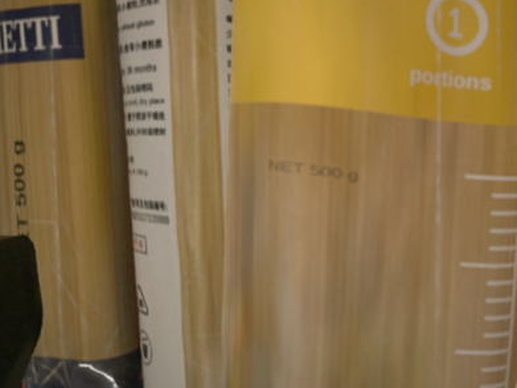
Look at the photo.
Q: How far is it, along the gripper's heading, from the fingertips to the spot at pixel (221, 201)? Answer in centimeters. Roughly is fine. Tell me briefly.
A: That'd be 9 cm.
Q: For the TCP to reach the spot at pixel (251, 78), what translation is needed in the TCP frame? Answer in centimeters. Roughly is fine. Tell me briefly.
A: The fingertips need to go 3 cm to the left, 0 cm up and 7 cm forward.
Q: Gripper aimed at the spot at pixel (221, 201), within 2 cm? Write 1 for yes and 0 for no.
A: 0
